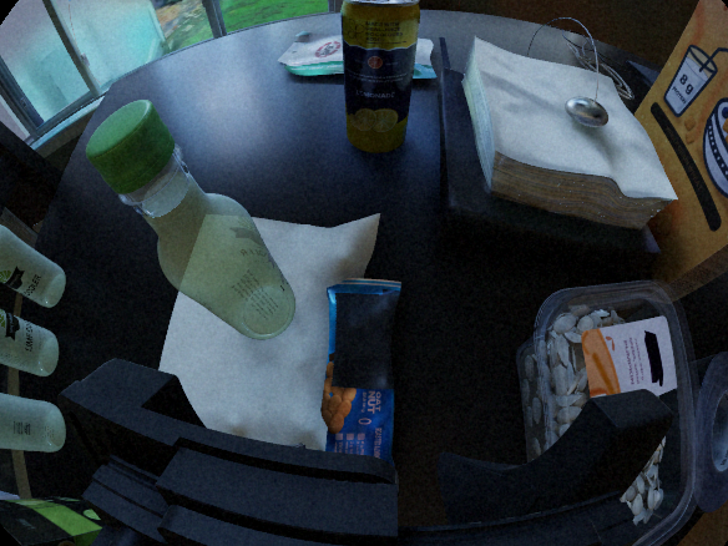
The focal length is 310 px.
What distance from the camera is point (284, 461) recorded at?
0.031 metres

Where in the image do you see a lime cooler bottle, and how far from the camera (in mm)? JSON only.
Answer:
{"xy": [29, 342], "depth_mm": 149}

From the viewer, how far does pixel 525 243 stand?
0.708 feet

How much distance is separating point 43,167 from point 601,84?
0.749m

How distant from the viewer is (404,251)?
0.229 m

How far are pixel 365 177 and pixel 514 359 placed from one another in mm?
190

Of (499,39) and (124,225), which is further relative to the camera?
(499,39)

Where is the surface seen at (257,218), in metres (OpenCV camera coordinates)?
(-0.087, -0.044, 0.239)

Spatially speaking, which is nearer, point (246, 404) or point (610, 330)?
point (610, 330)

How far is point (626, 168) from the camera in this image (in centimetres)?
17.4

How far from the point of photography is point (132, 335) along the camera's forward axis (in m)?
0.200

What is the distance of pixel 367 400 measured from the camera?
0.175 metres

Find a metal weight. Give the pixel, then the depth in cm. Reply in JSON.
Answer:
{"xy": [574, 107], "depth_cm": 17.6}

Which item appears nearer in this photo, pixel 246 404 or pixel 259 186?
pixel 246 404

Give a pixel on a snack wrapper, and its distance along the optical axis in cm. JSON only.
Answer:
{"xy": [365, 416], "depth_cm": 17.0}

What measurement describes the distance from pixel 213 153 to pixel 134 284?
155 millimetres

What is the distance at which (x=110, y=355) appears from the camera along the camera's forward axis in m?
0.192

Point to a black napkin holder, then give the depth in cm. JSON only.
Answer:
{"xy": [485, 220], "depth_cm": 20.0}

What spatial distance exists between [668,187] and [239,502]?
301 millimetres

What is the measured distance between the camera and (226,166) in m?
0.271

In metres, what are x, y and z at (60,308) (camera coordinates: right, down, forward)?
(-0.318, 0.036, 0.208)
